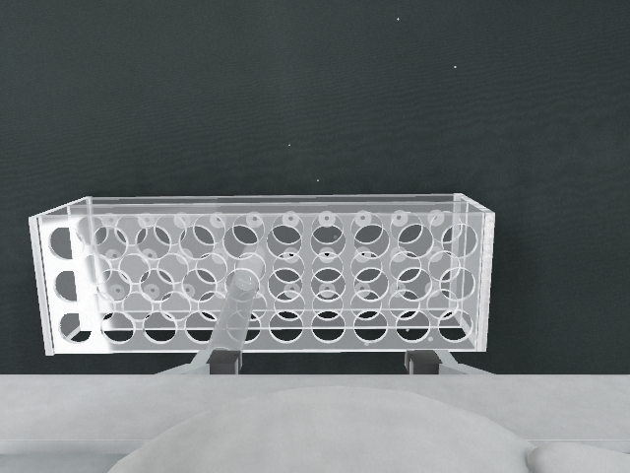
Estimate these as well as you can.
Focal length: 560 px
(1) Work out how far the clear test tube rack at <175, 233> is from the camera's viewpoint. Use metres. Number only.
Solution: 0.304
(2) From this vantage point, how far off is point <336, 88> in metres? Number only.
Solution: 0.357
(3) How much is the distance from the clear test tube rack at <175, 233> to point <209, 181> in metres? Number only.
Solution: 0.075
